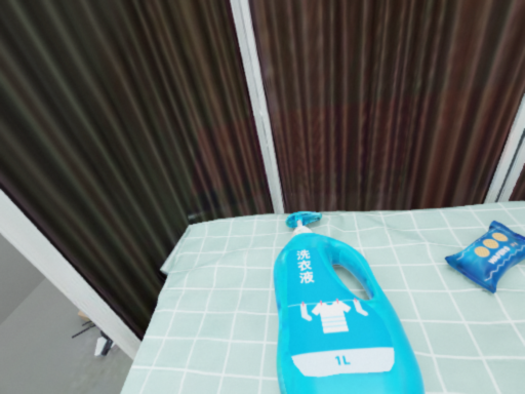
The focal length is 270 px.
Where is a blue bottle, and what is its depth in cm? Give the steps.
Location: (333, 323)
Edge pixels: (278, 316), (396, 312)
Apparent size = sqrt((396 - 278)^2 + (316 - 312)^2) = 118 px
Real size: about 12.9 cm
Distance from the camera = focal length * real size / apparent size = 270 * 12.9 / 118 = 29.5 cm
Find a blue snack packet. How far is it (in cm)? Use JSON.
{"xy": [499, 249], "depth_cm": 34.9}
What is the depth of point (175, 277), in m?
0.451
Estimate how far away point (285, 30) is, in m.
0.560
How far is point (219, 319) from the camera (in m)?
0.372
